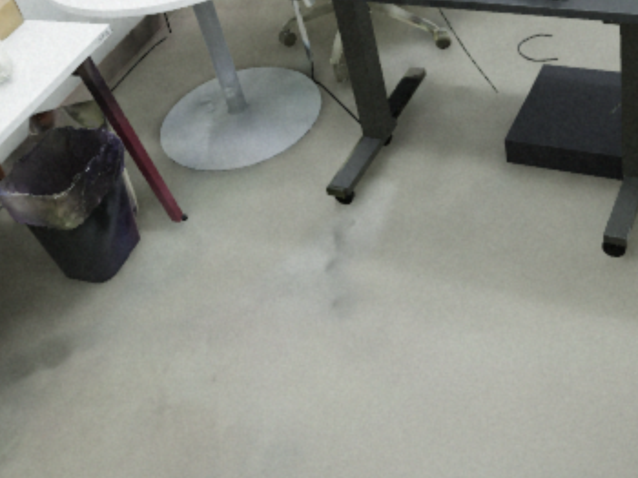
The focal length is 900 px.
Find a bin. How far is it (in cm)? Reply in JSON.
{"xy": [73, 210], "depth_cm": 252.1}
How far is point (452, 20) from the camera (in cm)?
351.6
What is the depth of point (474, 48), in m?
3.34
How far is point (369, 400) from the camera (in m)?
2.23
